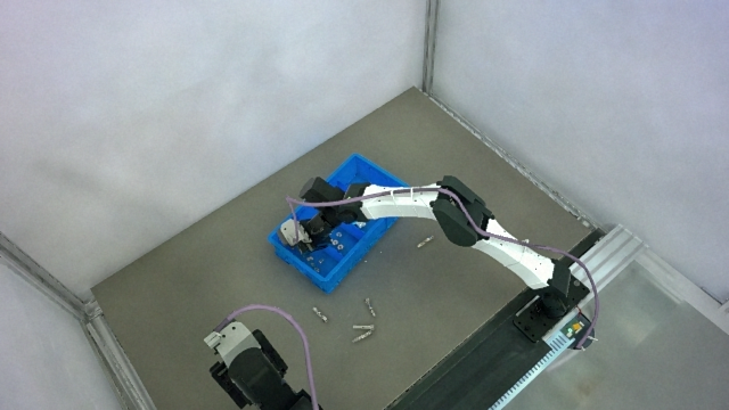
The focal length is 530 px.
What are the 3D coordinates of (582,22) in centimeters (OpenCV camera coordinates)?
(46.8, -39.3, 113.8)

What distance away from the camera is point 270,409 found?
0.759 metres

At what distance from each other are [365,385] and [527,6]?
3.120ft

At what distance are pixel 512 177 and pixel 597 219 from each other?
10.12 inches

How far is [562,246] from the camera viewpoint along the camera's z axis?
137.2 centimetres

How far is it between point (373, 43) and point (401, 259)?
1.936 ft

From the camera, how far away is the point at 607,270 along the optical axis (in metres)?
1.325

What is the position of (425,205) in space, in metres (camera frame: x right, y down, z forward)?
(0.121, 0.001, 1.055)

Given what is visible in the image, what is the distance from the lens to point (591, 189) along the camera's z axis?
141.2 cm

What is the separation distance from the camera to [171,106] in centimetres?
115.6

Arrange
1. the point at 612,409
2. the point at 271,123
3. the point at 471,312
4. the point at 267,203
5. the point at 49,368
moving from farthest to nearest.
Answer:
the point at 267,203 → the point at 271,123 → the point at 471,312 → the point at 612,409 → the point at 49,368

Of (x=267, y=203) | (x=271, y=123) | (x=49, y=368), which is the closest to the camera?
(x=49, y=368)

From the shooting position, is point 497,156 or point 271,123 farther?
point 497,156

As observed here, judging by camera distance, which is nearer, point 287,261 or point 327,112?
point 287,261

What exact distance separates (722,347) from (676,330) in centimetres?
10.0

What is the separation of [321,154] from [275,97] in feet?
0.926

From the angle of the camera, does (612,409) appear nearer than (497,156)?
Yes

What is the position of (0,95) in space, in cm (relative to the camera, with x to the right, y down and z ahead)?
(-62.5, -18.9, 91.1)

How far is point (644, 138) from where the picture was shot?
3.879 feet

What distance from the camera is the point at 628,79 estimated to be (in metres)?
1.128

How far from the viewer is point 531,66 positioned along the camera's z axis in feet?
4.373

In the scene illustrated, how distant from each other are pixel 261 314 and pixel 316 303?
13.7 centimetres

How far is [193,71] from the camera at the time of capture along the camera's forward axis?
3.713 feet
